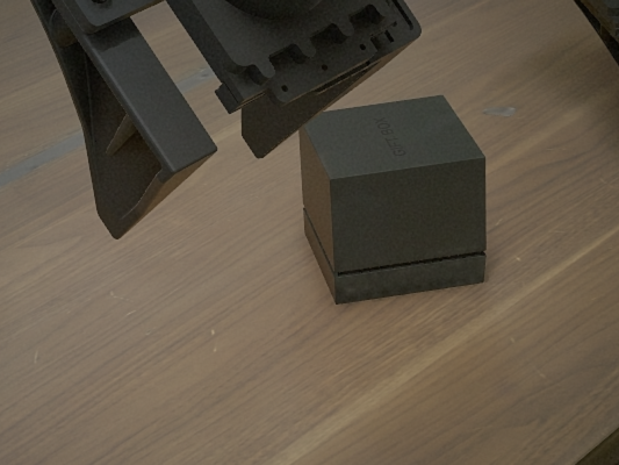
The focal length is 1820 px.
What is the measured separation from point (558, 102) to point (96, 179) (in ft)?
2.175

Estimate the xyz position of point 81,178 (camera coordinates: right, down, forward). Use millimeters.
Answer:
(-147, -35, 1176)

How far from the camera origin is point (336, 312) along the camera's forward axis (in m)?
1.013

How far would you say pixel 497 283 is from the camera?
1.032m

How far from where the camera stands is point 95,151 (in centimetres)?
62.3

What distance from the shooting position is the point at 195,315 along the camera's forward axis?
3.337 feet

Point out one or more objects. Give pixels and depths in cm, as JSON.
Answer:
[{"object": "black box", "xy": [372, 212], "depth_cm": 99.6}]

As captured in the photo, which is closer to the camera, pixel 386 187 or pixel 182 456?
pixel 182 456

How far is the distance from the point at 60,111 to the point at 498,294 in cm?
39.5

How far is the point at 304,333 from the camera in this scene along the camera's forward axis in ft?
3.265

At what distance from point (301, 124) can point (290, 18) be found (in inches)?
3.48

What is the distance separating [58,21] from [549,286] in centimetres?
50.1

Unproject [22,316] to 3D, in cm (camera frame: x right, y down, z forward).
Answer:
(-16.2, 4.8, 102.5)

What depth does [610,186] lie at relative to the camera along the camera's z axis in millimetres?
1129

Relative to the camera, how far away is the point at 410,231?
39.63 inches

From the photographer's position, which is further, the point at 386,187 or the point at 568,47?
the point at 568,47

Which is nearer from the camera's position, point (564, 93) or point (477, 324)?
point (477, 324)

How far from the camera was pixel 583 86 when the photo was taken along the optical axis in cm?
126.3
